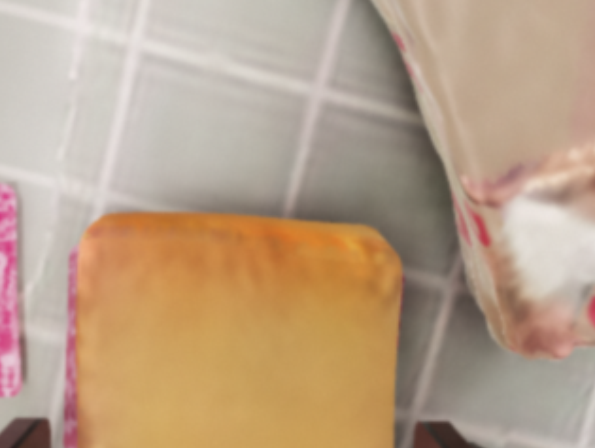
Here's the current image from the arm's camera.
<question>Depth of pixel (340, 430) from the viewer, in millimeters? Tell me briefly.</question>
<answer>The picture puts pixel (340, 430) at a depth of 125 mm.</answer>
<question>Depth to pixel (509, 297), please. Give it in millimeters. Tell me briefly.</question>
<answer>The camera is separated from pixel (509, 297) by 123 mm.</answer>
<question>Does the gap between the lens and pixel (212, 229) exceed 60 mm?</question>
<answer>Yes</answer>
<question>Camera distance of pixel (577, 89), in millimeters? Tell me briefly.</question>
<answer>The distance between the lens and pixel (577, 89) is 121 mm.</answer>
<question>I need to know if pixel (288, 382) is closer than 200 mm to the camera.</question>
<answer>Yes</answer>
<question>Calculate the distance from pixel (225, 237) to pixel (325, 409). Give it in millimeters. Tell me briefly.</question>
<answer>As the crow flies, pixel (225, 237) to pixel (325, 409) is 43 mm.</answer>
